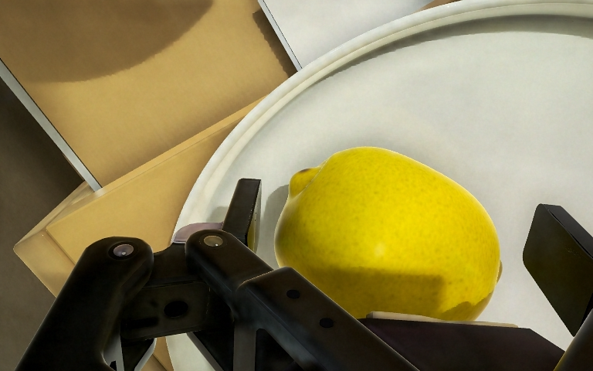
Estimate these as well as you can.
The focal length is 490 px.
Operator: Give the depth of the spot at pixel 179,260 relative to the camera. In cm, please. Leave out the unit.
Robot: 11.4
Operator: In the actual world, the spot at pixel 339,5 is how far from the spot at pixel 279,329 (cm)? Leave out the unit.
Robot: 14.4
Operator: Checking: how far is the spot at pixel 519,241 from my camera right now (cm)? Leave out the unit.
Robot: 19.2
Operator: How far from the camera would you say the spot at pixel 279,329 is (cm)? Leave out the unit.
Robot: 8.3
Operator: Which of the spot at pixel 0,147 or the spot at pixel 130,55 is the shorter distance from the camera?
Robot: spot at pixel 130,55
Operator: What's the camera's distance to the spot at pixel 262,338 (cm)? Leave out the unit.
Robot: 9.2
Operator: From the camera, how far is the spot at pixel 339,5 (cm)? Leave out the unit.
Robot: 19.0
